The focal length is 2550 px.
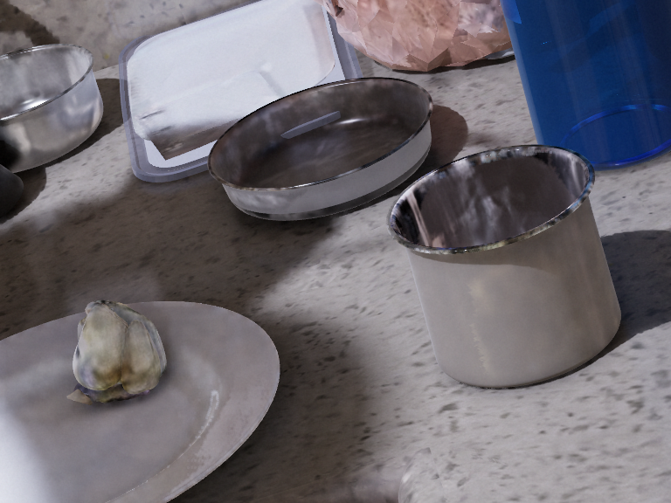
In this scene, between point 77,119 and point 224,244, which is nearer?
point 224,244

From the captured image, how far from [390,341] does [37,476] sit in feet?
0.612

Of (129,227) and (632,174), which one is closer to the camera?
(632,174)

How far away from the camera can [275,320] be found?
132.4 centimetres

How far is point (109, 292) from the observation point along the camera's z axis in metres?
1.405

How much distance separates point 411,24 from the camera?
5.018 ft

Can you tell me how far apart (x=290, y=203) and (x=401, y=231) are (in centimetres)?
20.5

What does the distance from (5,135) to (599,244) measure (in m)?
0.495

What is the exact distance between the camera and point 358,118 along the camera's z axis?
1.508m

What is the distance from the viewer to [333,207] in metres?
1.404

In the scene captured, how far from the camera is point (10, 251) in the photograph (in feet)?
4.890

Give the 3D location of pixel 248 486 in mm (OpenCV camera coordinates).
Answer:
(-40, 109, 1186)

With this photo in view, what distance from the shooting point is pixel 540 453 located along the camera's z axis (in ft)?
3.747

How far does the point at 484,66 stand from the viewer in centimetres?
153.6

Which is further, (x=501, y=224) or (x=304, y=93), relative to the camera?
(x=304, y=93)

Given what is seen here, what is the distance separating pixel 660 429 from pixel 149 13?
666mm

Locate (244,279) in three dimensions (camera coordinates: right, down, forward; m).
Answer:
(-0.049, 0.015, 1.375)
